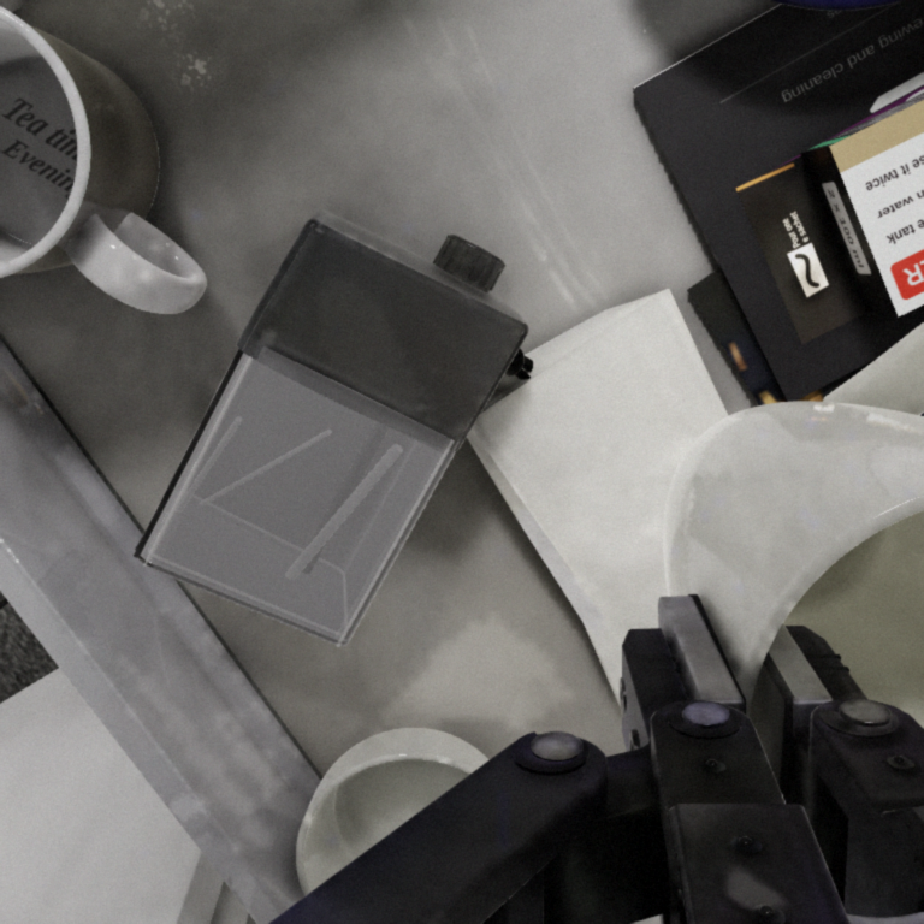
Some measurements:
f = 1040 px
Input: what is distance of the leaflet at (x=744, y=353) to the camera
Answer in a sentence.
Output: The camera is separated from the leaflet at (x=744, y=353) by 44.6 cm.
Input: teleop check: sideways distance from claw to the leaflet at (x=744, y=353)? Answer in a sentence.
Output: To line the gripper up with the leaflet at (x=744, y=353), it needs to move 7.2 cm to the right.
